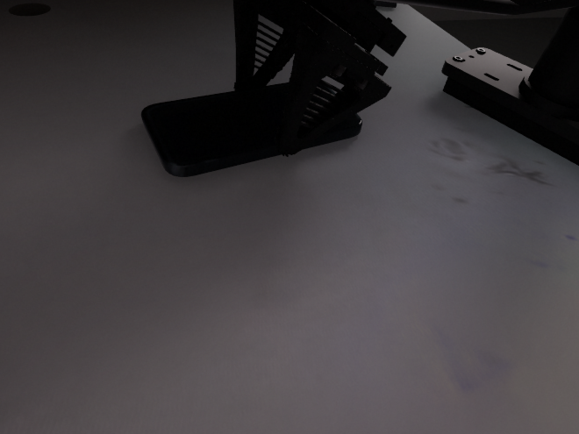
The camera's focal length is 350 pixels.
[request] Camera distance of the spot at (161, 147) in m? Number only.
[reply] 0.237
[request] What's the distance between the large black phone at pixel (254, 115) and the spot at (484, 110) in m? Number only.
[reply] 0.208
[request] Let me know the depth of the large black phone at pixel (254, 115). In m, please. Number only.
[reply] 0.270
